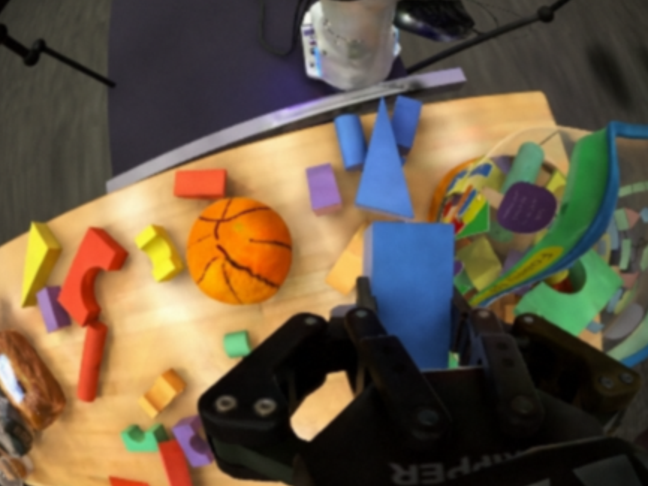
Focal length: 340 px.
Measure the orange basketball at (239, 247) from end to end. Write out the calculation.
Actual span ≈ 13.0 cm
Endpoints: (239, 197), (239, 305)
Span in the image = 305 − 197 = 108 px
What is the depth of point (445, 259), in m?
0.142
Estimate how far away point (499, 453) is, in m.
0.061
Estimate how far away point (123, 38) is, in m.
0.593
